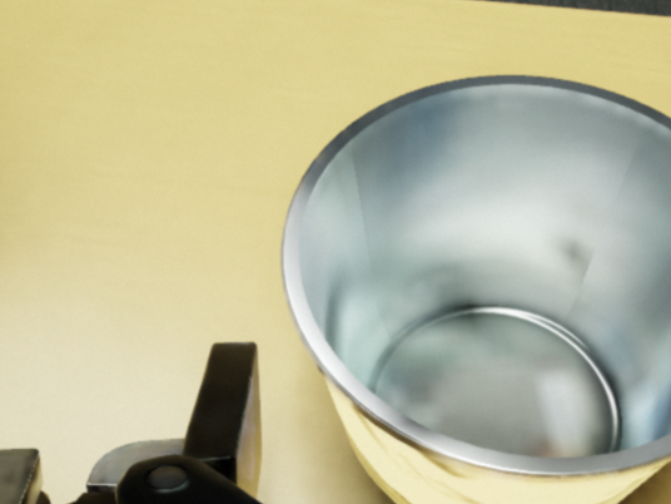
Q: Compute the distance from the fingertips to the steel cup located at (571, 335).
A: 43 mm
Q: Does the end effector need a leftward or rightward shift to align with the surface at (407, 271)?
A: left
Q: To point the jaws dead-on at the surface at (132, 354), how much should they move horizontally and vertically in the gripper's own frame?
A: left 75 mm, then down 17 mm
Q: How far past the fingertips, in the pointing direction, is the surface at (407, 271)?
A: 36 mm
